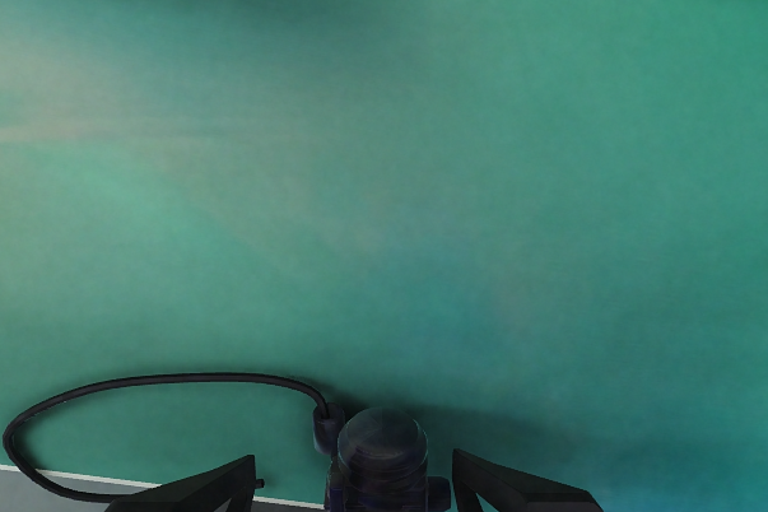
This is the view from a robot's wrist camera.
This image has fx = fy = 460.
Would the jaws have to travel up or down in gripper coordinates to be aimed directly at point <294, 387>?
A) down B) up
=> B
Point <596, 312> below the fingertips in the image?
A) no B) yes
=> A
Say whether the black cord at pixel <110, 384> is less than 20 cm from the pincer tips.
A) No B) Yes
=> B
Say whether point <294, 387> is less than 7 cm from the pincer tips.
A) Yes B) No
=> A
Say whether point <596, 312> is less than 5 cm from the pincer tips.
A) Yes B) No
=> B
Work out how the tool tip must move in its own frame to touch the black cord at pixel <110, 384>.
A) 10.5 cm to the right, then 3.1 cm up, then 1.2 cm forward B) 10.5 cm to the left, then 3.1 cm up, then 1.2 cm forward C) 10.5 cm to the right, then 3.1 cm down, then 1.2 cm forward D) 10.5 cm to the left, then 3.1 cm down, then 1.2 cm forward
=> B
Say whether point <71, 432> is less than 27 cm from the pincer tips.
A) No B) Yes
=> B
